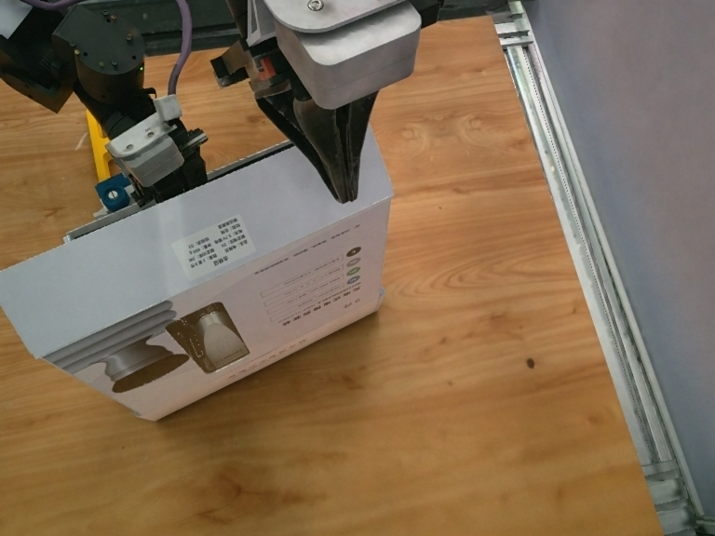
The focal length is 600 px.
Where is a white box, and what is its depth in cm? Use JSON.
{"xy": [101, 319], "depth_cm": 39.3}
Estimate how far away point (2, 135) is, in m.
0.74
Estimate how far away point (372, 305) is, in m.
0.66
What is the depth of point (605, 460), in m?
0.64
